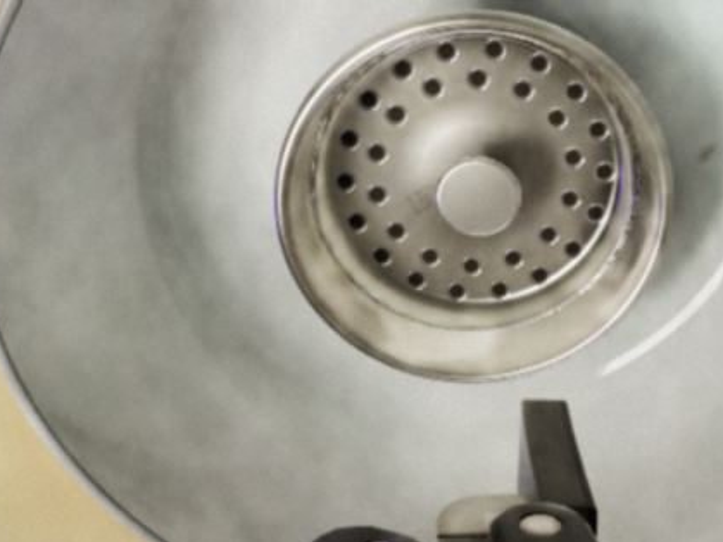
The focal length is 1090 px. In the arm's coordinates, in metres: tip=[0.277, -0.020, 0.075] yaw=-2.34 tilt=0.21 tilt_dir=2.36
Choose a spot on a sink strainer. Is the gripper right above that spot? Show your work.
Sink strainer: at (513, 214)
Going straight down, the gripper lands at: (594, 222)
Error right in the picture ≈ -0.019 m
Error up in the picture ≈ 0.007 m
Picture right, in the arm's axes = (cos(yaw), sin(yaw)) = (cos(-2.34), sin(-2.34)) = (-0.696, -0.718)
Picture up, in the arm's axes = (-sin(yaw), cos(yaw)) = (0.718, -0.696)
Move = error right × picture right + error up × picture up = -0.019 × (-0.696, -0.718) + 0.007 × (0.718, -0.696) = (0.018, 0.009) m
Target = tip + move = (0.277, -0.020) + (0.018, 0.009) = (0.295, -0.011) m
Length of the move = √(0.018² + 0.009²) = 0.02012 m
Lined up (within 0.02 m)? 0.02012 ≥ 0.02, so no
